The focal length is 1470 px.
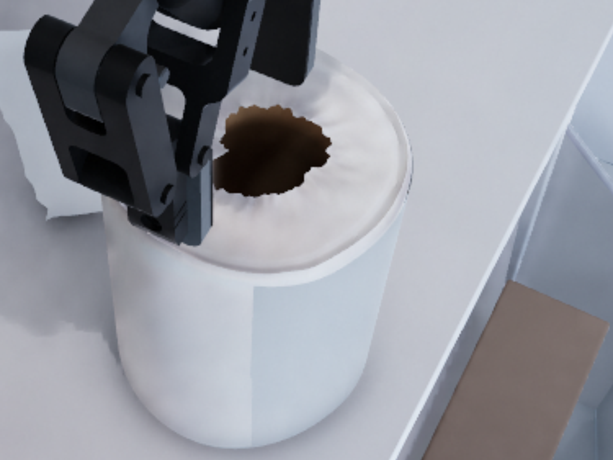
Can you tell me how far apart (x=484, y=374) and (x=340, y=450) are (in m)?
0.276

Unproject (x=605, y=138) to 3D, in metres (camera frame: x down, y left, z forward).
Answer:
(-0.053, -0.173, 0.868)

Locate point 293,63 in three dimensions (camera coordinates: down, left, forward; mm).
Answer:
(-47, 4, 418)

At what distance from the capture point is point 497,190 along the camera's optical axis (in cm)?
58.9

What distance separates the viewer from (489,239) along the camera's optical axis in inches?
22.65

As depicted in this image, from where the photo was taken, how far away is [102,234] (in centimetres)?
56.6

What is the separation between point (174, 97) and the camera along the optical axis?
0.470 meters

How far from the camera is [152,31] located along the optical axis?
34.5 cm

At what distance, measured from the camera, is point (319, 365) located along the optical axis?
48.6 centimetres

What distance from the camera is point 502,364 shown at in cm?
78.7

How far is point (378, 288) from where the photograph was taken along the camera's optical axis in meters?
0.482

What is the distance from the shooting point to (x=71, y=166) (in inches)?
13.18

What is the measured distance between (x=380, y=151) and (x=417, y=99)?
0.513ft

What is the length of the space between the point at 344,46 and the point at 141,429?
7.80 inches

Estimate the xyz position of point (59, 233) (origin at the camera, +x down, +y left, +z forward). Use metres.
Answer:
(0.001, 0.095, 0.565)
